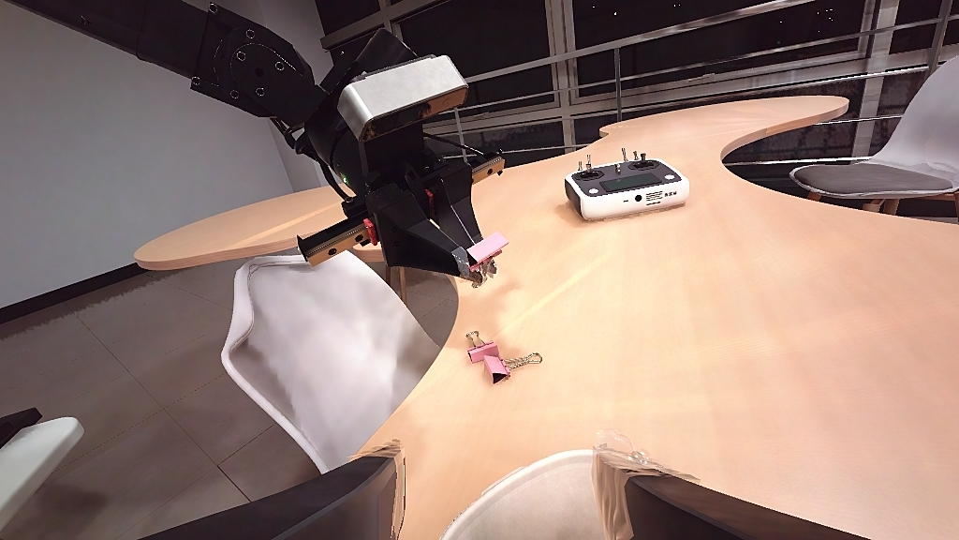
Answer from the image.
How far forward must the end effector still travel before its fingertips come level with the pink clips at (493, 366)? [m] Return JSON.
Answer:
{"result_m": 0.251}
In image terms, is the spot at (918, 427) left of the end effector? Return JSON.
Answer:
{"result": false}
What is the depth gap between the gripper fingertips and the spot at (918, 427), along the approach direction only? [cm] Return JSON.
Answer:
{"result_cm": 14.8}
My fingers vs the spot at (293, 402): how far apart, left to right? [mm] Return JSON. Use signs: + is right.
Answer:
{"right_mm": -195}
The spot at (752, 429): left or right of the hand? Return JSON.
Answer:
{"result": "right"}
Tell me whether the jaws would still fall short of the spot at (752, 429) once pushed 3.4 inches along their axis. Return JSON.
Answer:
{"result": true}
